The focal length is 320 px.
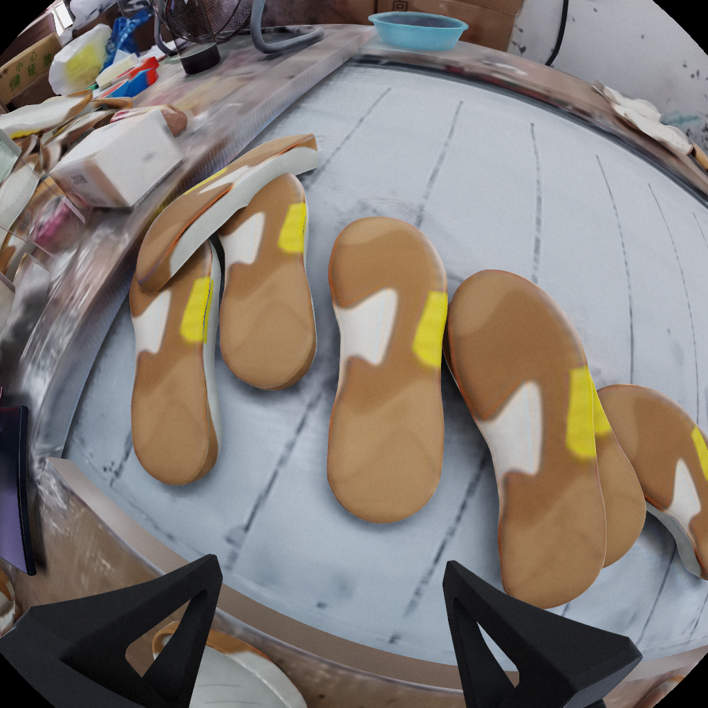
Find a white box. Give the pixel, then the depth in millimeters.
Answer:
(113, 182), 230 millimeters

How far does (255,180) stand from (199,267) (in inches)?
4.21

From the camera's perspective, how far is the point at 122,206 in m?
0.268

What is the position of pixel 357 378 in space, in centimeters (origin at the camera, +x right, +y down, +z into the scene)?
(0.2, 1.7, 21.6)

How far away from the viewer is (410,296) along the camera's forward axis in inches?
9.25

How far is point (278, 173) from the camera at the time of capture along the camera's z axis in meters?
0.298

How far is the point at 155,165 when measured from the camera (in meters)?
0.263

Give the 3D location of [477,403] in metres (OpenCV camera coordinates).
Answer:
(0.081, 0.032, 0.197)

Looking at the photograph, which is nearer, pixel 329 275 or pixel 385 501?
pixel 385 501

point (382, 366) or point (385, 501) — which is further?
point (382, 366)

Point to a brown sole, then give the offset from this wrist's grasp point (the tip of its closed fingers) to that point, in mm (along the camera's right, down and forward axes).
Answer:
(525, 333), offset (126, -96, 99)

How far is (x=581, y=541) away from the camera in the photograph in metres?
0.144

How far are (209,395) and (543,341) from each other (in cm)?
24.3

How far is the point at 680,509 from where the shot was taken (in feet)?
0.464

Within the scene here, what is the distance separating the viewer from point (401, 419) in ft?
0.672

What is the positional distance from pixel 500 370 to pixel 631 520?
17.0 cm

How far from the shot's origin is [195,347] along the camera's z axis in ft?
0.753

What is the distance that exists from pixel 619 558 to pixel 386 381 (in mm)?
245

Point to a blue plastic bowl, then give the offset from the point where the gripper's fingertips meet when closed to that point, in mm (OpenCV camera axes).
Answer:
(422, 29), offset (148, -744, 300)

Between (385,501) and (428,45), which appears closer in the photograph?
(385,501)
